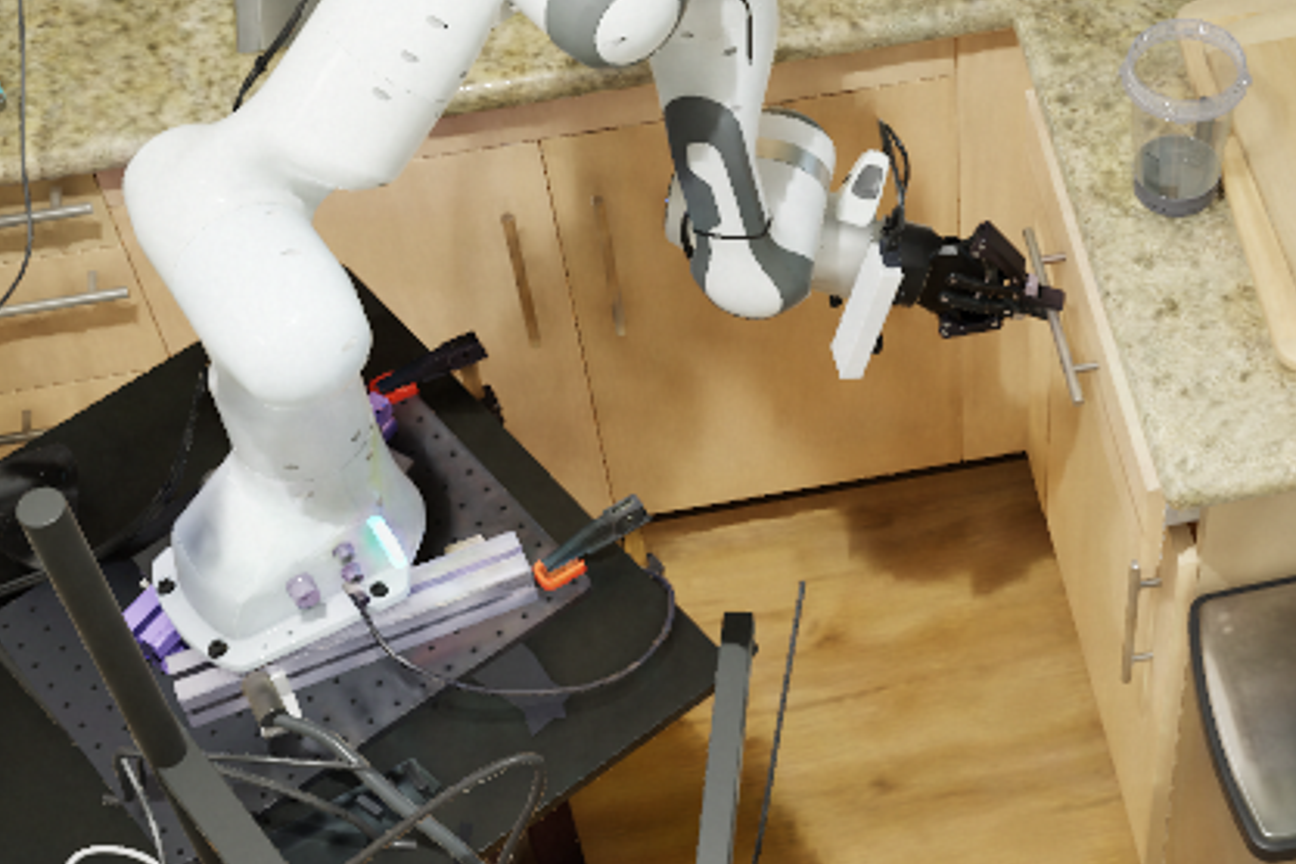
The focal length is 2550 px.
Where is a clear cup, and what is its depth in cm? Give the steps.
Location: (1163, 79)
Opposite edges: (1179, 19), (1200, 210)
Apparent span = sqrt((1200 - 1179)^2 + (210 - 19)^2) = 192 px
True span ≈ 16.8 cm
Distance from the camera = focal length * true span / apparent span = 2550 * 16.8 / 192 = 223.1 cm
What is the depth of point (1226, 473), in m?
2.054
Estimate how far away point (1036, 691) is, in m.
2.927
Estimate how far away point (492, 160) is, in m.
2.445
